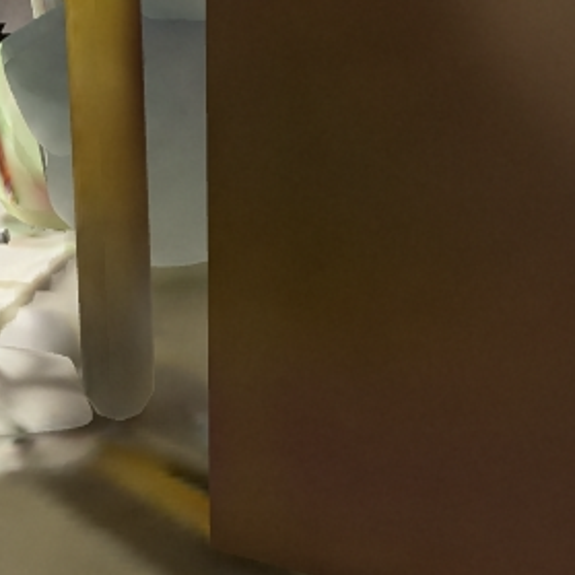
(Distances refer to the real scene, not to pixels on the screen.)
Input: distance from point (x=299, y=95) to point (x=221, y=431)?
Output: About 2 in.
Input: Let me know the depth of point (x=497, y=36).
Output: About 5 in.
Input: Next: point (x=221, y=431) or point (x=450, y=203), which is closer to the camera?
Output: Point (x=450, y=203).
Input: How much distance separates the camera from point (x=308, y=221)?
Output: About 6 in.
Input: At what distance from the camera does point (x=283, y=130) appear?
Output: About 6 in.
